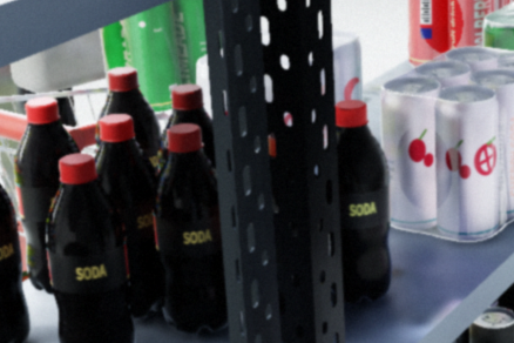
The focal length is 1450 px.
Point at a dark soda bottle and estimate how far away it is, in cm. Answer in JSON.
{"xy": [72, 235], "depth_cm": 108.3}
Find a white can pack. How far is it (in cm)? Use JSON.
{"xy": [454, 169], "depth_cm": 131.3}
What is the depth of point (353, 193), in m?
1.181
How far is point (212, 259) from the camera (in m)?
1.160
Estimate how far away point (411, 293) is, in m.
1.245
